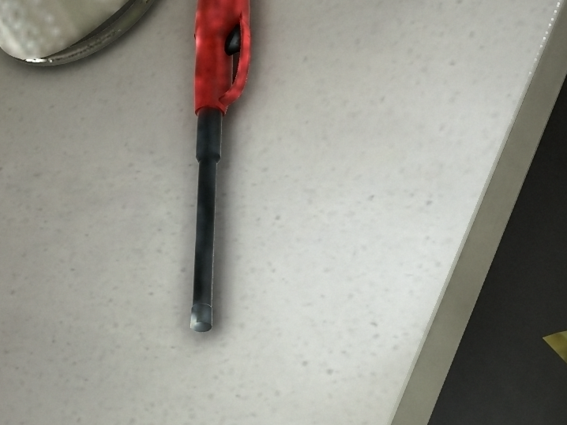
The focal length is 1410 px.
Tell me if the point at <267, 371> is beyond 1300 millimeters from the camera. no
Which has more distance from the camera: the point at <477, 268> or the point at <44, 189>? the point at <44, 189>
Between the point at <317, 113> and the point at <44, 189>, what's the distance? 185 millimeters
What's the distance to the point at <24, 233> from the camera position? 868 millimeters
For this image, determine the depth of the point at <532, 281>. 838 millimeters
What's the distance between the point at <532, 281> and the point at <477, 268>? 108 millimeters
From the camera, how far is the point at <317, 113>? 815 millimeters
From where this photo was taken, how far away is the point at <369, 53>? 823 millimeters
